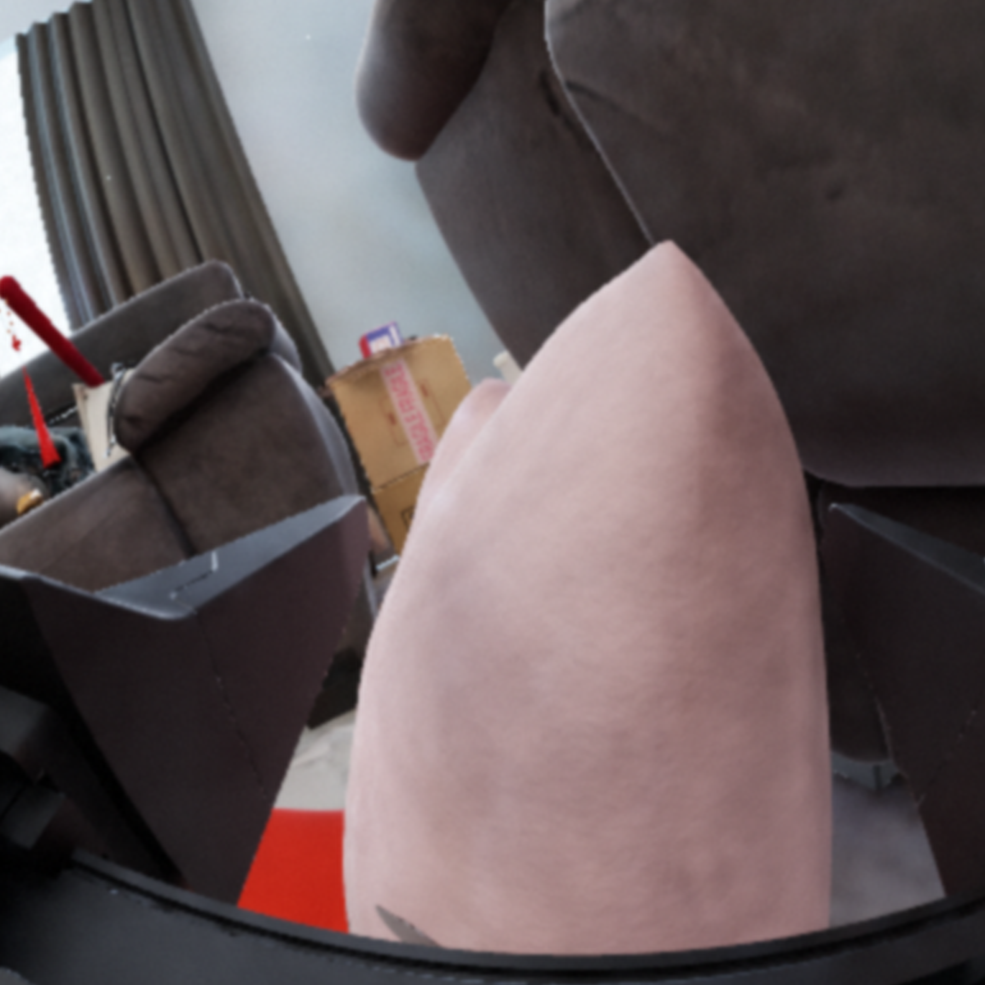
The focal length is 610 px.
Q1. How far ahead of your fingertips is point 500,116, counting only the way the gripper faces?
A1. Close to 18.3 cm.

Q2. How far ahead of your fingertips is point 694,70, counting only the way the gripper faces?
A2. Close to 5.4 cm.

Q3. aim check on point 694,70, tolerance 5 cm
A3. no

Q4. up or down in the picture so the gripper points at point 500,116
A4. Camera frame says up.

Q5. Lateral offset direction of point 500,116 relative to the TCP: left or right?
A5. Left, that's it.

